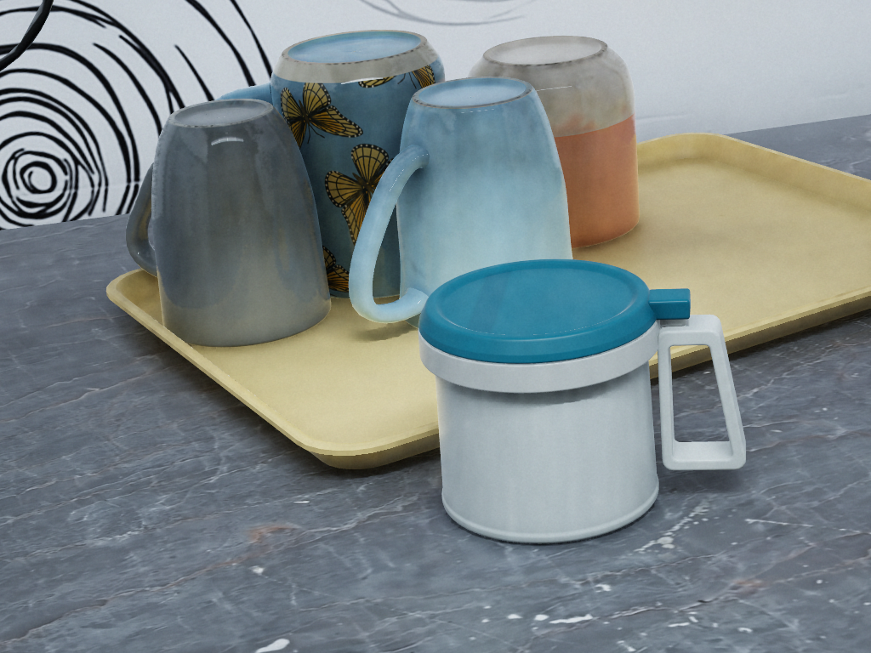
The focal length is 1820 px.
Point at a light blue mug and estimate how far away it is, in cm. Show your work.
Pixel: (447, 180)
Opposite edges: (363, 221), (562, 171)
Size in the image = √((562 - 363)² + (221 - 171)²) = 205 px
True size ≈ 9.6 cm
Depth = focal length · true size / size in the image = 1820 · 9.6 / 205 = 85.2 cm
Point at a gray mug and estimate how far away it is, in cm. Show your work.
Pixel: (206, 252)
Opposite edges: (202, 103), (240, 346)
Size in the image = √((240 - 202)² + (346 - 103)²) = 246 px
True size ≈ 11.8 cm
Depth = focal length · true size / size in the image = 1820 · 11.8 / 246 = 87.3 cm
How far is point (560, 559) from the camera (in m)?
0.639
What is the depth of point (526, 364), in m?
0.620
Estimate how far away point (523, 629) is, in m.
0.597
